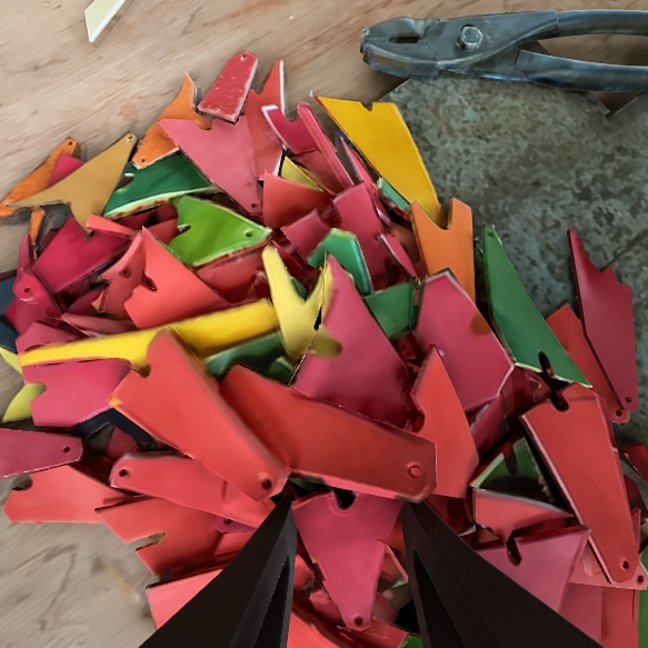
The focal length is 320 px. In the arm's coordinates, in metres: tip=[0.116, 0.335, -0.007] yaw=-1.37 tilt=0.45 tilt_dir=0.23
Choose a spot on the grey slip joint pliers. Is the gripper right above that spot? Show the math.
Grey slip joint pliers: pixel (405, 46)
Going straight down, the gripper lands at: (348, 503)
Error right in the image: about 0.031 m
Error up in the image: about 0.184 m
Image right, in the arm's axes = (cos(yaw), sin(yaw)) = (cos(-1.37), sin(-1.37)) = (0.199, -0.980)
Image up, in the arm's axes = (-sin(yaw), cos(yaw)) = (0.980, 0.199)
Move = error right * image right + error up * image up = 0.031 * (0.199, -0.980) + 0.184 * (0.980, 0.199) = (0.186, 0.006) m
Goal = tip + move = (0.116, 0.335) + (0.186, 0.006) = (0.302, 0.341) m
Length of the move = sqrt(0.186^2 + 0.006^2) = 0.186 m
Lined up (within 0.02 m)? 0.186 >= 0.02, so no
